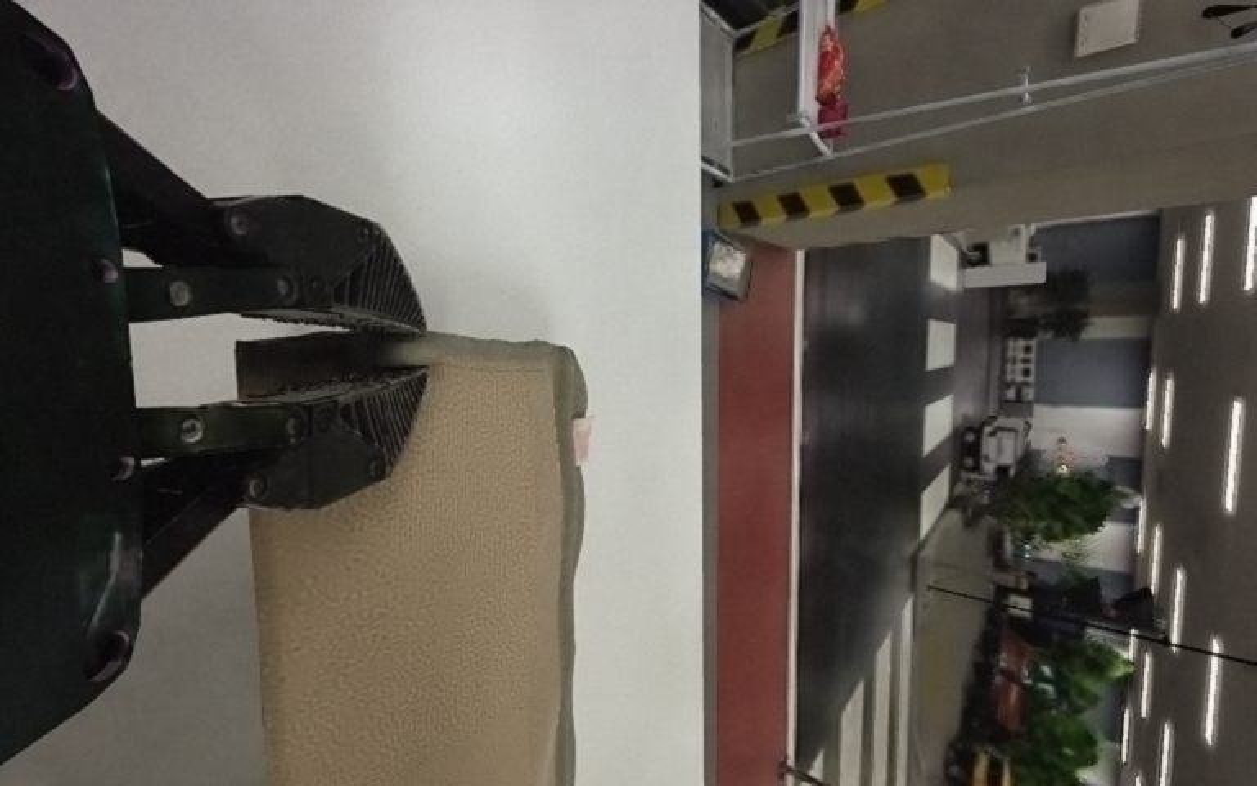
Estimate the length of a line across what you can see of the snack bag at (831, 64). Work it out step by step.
Actual size: about 20.8 cm
Edges: (827, 106), (835, 36)
Apparent size = sqrt((835 - 827)^2 + (106 - 36)^2) = 70 px
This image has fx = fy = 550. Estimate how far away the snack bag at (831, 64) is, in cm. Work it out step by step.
Depth = focal length * actual size / apparent size = 550 * 20.8 / 70 = 163.4 cm
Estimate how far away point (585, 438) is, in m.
0.34
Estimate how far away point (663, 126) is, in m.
0.51
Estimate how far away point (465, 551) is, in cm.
21.9
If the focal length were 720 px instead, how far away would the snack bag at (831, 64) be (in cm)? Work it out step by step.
Depth = focal length * actual size / apparent size = 720 * 20.8 / 70 = 213.9 cm
